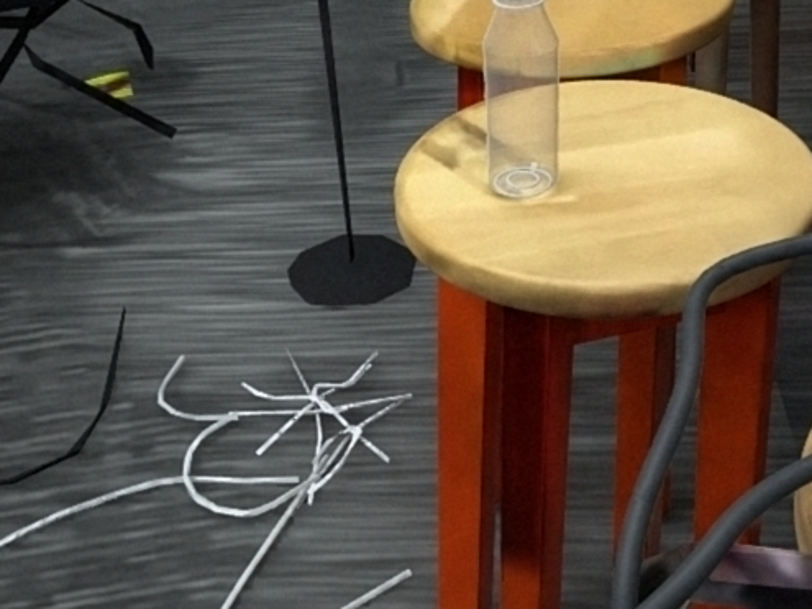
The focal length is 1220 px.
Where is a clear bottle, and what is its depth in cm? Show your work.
Pixel: (533, 158)
Endpoints: (484, 76), (559, 76)
Apparent size = 559 - 484 = 75 px
Actual size ~ 5.5 cm
Distance from the camera = focal length * actual size / apparent size = 1220 * 5.5 / 75 = 89.5 cm
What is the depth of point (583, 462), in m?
1.639
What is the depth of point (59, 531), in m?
1.605
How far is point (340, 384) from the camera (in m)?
1.766
